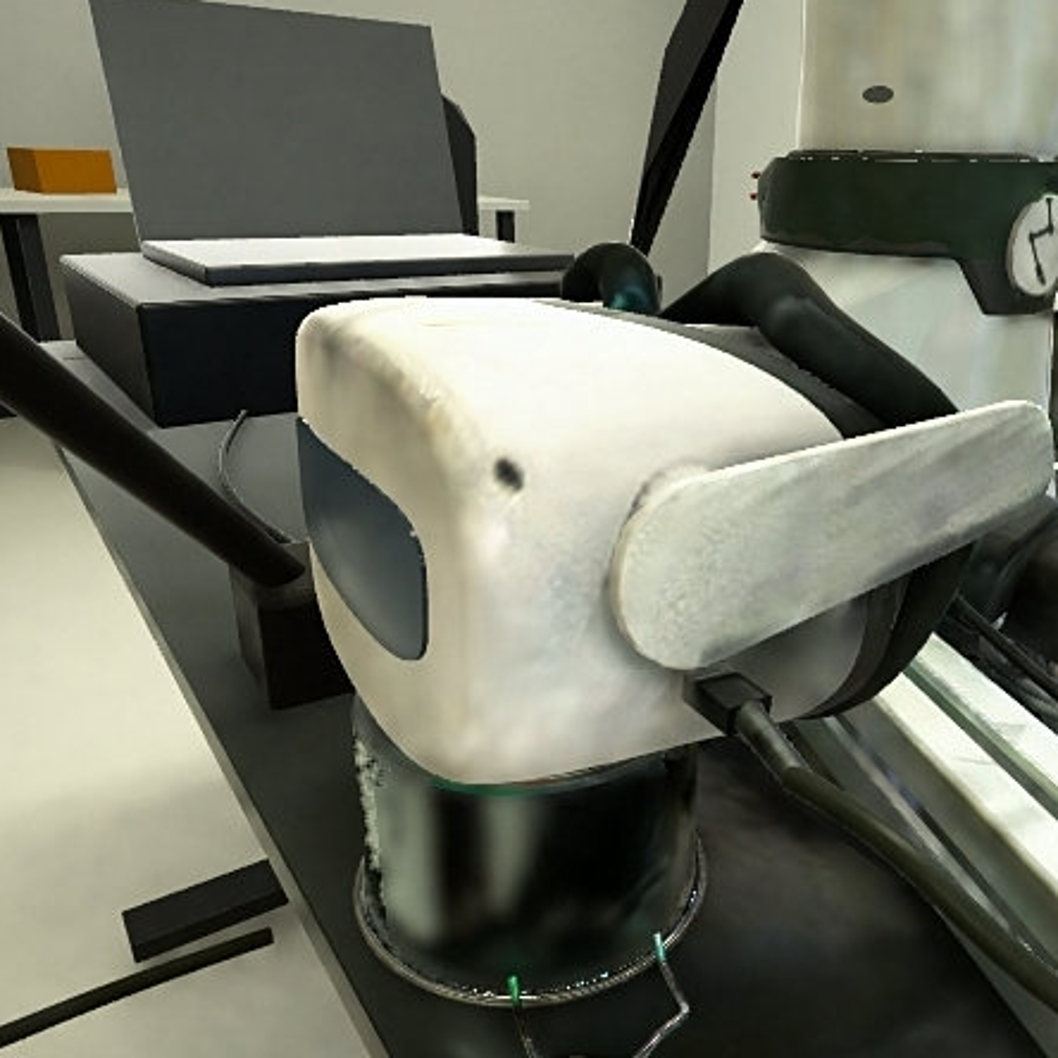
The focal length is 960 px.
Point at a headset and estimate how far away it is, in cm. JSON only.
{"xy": [680, 587], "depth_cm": 16.3}
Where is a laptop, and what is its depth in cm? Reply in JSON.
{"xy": [344, 117], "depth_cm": 100.1}
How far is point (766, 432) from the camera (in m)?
0.178
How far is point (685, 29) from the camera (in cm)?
48.4
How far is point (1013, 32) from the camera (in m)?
0.328
